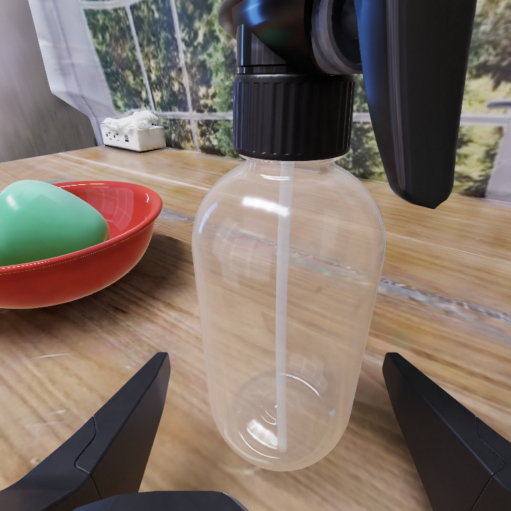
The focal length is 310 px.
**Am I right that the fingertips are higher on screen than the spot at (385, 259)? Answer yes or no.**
No.

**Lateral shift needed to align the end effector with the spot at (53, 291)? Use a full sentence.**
The left-right offset of the spot at (53, 291) with respect to the end effector is 5.0 inches to the left.

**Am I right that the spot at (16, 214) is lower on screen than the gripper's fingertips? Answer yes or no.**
No.

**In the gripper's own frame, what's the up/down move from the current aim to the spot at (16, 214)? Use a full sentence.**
To bring the jaws onto the spot at (16, 214) vertically in the wrist view, the gripper should travel 1.1 inches up.

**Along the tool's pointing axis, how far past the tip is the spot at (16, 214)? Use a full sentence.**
Looking down the gripper's axis, the fingertips are behind the spot at (16, 214) by 3.8 inches.

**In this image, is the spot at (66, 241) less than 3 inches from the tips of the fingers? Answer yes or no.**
no

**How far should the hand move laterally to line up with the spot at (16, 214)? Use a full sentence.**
Relative to the jaws, the side-to-side position of the spot at (16, 214) is 6.3 inches to the left.

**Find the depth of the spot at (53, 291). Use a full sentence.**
The spot at (53, 291) appears at a camera distance of 7.4 inches.

